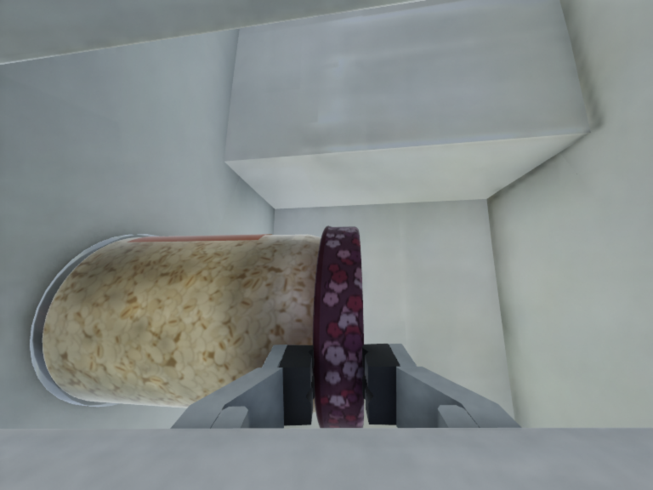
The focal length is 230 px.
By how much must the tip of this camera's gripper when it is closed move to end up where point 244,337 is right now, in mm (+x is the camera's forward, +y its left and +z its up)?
(2, 36, 8)

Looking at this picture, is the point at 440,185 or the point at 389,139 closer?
the point at 389,139

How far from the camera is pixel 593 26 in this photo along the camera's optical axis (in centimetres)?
21.0

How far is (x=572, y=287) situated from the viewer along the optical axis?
0.230 metres

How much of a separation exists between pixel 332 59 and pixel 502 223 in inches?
12.53

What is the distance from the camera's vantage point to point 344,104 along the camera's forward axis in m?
0.256

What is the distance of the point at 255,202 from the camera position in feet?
1.125

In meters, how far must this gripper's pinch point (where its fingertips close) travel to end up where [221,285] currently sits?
0.056

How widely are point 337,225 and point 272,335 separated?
321 mm

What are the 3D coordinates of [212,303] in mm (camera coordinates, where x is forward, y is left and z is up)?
(93, 47, -24)

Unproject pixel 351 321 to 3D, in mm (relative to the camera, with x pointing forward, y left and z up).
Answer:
(81, -9, -27)

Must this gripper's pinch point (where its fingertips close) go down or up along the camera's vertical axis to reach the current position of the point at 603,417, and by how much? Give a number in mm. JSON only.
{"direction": "down", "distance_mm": 111}

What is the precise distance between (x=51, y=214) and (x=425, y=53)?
0.347 m

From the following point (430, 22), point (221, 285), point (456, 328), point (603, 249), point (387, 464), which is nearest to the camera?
point (387, 464)

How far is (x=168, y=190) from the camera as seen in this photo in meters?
0.182

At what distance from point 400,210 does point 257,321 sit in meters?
0.346

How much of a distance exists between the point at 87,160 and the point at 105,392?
12.1cm

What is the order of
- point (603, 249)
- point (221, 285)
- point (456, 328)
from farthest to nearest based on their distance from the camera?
point (456, 328)
point (603, 249)
point (221, 285)

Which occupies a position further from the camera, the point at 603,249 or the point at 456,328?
the point at 456,328

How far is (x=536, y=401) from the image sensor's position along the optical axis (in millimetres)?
274

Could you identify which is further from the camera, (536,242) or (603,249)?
(536,242)

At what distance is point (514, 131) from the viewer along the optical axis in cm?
22.3

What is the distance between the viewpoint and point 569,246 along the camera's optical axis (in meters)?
0.233

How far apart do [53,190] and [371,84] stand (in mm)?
281

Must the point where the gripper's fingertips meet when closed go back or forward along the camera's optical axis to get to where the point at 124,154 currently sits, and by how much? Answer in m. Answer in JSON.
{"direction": "forward", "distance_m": 0.061}

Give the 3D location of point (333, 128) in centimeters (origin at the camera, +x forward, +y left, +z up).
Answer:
(25.2, -0.8, 13.0)

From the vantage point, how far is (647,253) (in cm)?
17.4
